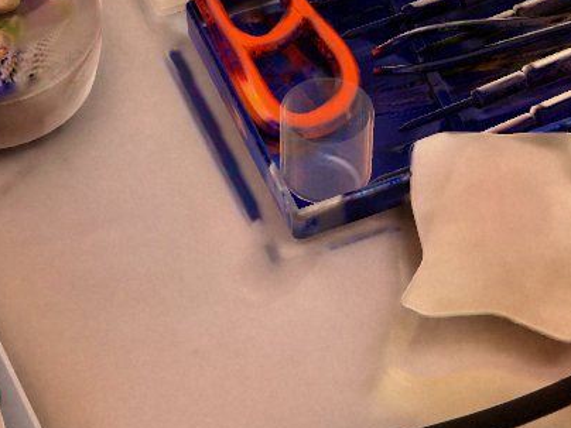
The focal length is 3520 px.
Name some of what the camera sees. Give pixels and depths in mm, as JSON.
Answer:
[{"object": "white wipe", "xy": [522, 195], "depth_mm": 749}, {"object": "small clear cap", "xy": [324, 127], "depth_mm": 764}, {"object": "precision screwdriver", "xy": [501, 88], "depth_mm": 772}, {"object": "black cable", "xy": [517, 413], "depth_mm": 699}]

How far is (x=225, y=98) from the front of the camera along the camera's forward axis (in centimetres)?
77.6

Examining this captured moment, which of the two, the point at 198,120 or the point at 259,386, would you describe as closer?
the point at 259,386

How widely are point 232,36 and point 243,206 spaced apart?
0.041m

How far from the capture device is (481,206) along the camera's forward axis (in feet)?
2.448

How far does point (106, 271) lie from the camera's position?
75.1 centimetres

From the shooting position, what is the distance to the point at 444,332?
73.8cm

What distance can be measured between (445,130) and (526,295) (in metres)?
0.054

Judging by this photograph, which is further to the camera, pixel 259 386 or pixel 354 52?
pixel 354 52

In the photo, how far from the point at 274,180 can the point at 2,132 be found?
0.200ft

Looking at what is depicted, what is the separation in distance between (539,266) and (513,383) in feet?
0.088

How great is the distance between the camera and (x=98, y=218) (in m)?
0.761

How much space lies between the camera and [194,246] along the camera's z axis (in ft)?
2.477

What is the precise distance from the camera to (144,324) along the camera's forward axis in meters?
0.742

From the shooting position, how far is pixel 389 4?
795mm

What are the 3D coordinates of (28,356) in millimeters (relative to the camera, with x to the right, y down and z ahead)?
(-54, 30, 737)

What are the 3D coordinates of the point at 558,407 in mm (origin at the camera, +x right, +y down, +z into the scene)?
(55, 39, 704)
